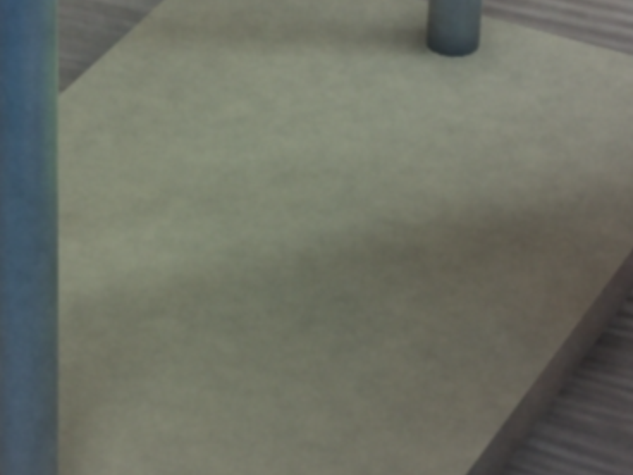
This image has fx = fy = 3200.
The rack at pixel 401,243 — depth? approx. 0.645 metres
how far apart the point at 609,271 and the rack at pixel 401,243 approx. 0.042 metres
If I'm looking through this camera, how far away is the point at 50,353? approx. 0.545 metres
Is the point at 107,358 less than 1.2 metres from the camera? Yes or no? yes
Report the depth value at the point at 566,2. approx. 0.757 metres
